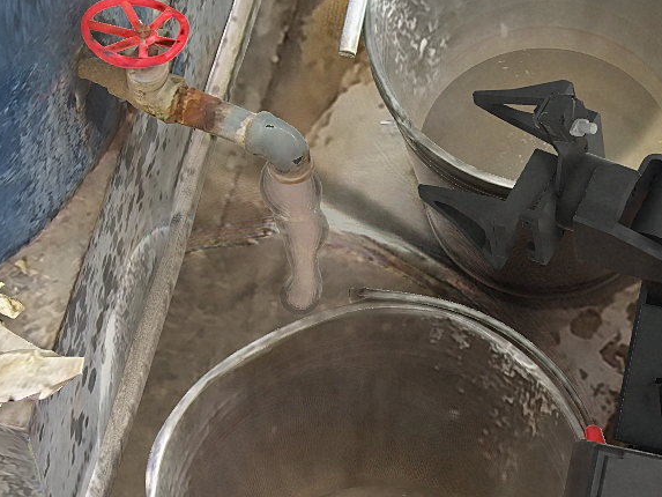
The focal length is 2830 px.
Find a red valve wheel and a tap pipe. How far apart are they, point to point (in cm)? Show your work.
Red valve wheel: at (176, 49), depth ≈ 202.0 cm
Tap pipe: at (153, 99), depth ≈ 206.9 cm
Offset across the image ≈ 4.1 cm
Depth offset = 206.9 - 202.0 = 4.9 cm
Distance = sqrt(offset across the image^2 + depth offset^2) = sqrt(4.1^2 + 4.9^2) = 6.4 cm
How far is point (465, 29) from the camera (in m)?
2.633
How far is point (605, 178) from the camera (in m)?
1.994
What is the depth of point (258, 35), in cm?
279.4
